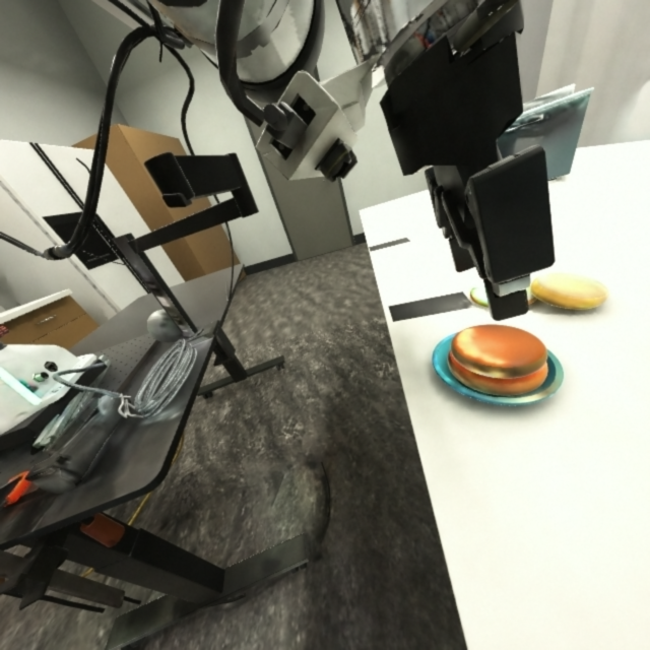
Give the depth of the orange-brown disc located at (510, 355) relative to the camera. (Unit: centimetres) Answer: 17.3 cm
i need the depth for the spot at (338, 446)
(Unit: centimetres) Answer: 102.2 cm
What depth would a depth sensor at the camera report for the spot at (95, 493)? (Unit: centimetres) Answer: 28.4 cm
Estimate how far the orange-brown disc located at (510, 355) lies from the spot at (648, 280) in the physical scene. (Unit: centimetres) Answer: 24.2 cm
Depth to the spot at (479, 194), please. (Unit: centimetres) Answer: 11.0 cm
